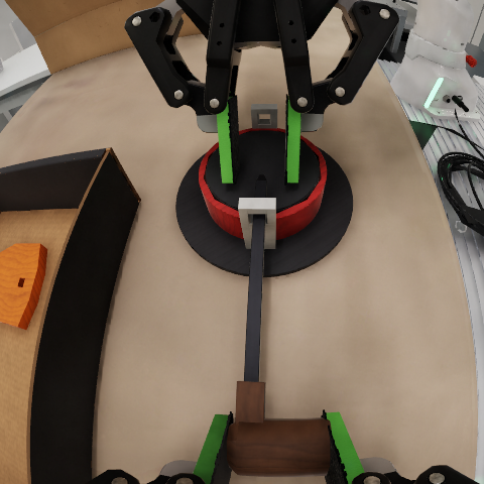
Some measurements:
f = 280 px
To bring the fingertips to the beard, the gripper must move 188 mm left, 60 mm up and 44 mm forward.
